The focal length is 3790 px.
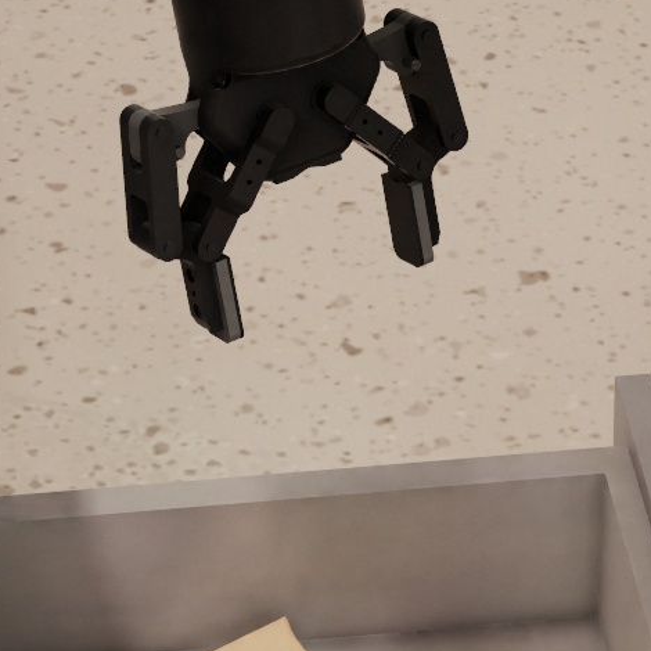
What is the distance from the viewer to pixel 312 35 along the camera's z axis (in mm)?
1482

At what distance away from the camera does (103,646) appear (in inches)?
69.98

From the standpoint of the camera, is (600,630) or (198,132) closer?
(198,132)

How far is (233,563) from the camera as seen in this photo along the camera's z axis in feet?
5.764

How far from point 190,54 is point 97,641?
1.242ft

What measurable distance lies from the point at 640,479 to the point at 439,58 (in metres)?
0.283

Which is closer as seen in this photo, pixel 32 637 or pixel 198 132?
pixel 198 132

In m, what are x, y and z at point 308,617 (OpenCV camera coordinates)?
(-0.008, 0.137, 1.782)

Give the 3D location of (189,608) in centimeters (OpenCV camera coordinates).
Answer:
(-6.4, 13.2, 177.0)

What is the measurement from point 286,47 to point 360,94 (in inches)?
2.46

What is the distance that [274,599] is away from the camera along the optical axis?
1.773 metres

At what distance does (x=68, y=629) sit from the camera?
5.803 feet

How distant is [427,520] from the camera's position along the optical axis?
1756mm

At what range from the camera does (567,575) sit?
178.7cm

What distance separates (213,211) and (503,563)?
13.12 inches

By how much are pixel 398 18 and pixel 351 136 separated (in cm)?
5.4

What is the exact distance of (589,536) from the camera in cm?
177.4

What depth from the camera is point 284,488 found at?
5.722 ft

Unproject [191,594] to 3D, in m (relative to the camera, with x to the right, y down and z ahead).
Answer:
(-0.062, 0.125, 1.765)

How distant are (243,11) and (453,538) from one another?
0.376m
